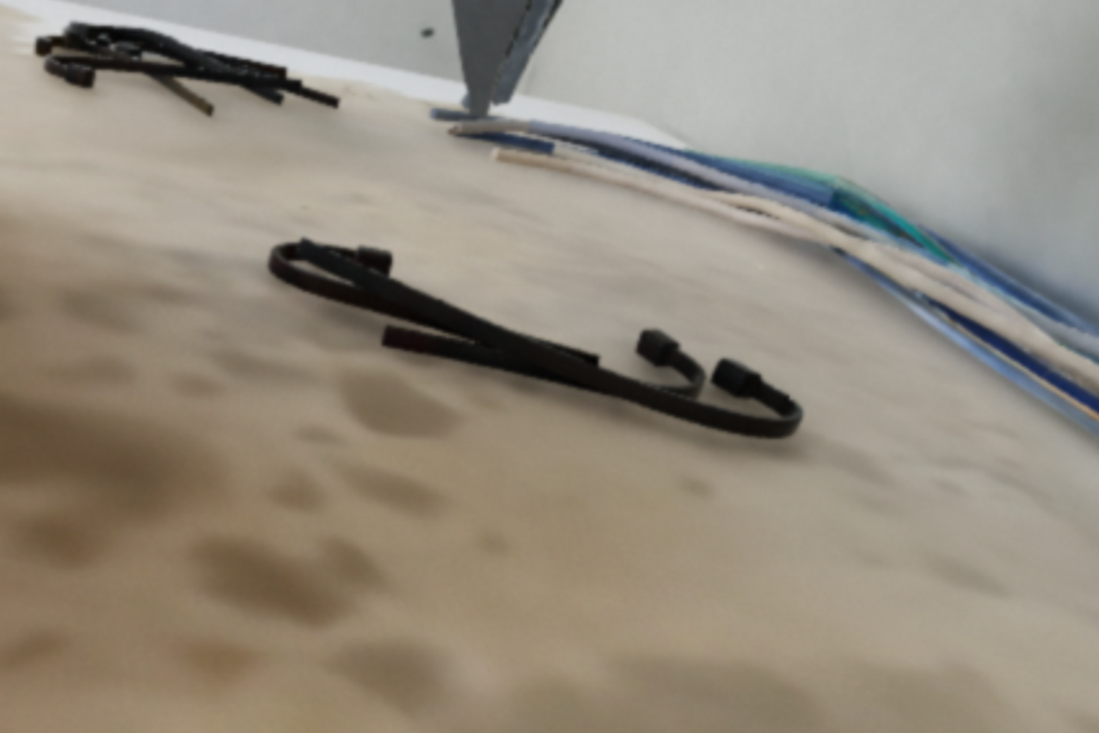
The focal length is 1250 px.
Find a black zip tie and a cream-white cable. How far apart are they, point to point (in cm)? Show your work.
Black zip tie: pixel (437, 341), depth: about 30.7 cm
Cream-white cable: pixel (741, 215), depth: about 57.7 cm
Gap across the image: about 16.5 cm
Depth gap = 57.7 - 30.7 = 27.0 cm
Total distance = sqrt(gap across the image^2 + depth gap^2) = sqrt(16.5^2 + 27.0^2) = 31.6 cm
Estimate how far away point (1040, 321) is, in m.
0.460
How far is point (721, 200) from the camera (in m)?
0.594
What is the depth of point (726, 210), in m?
0.582
